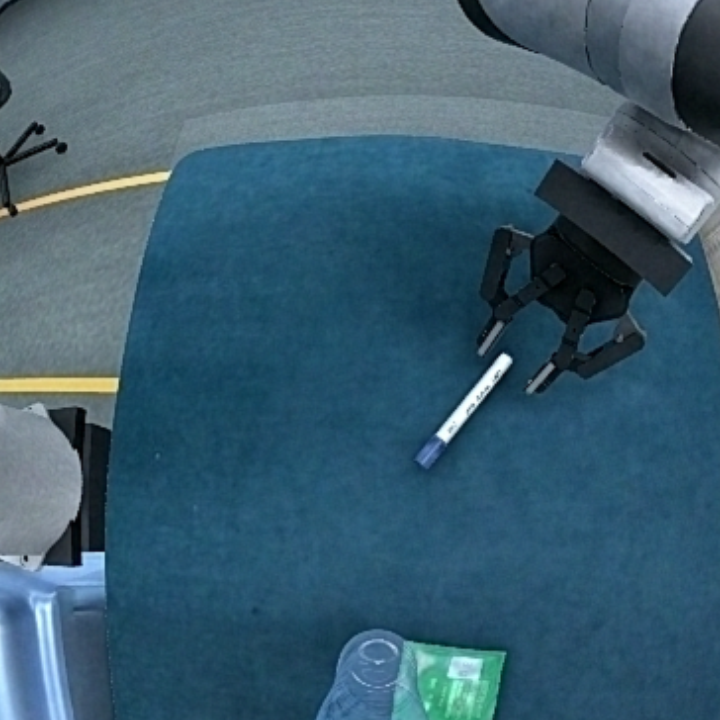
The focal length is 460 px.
How much distance separates the camera from the clear bottle seen at (x=374, y=679) (cm)? A rough figure will do. Return JSON. Answer: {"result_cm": 17}
49 centimetres: is pixel (x=0, y=477) farther than that from the camera? Return JSON. Answer: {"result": false}
What's the range from the camera to pixel (x=337, y=416) (cm)? A rough figure will do. Return JSON. Answer: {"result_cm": 43}
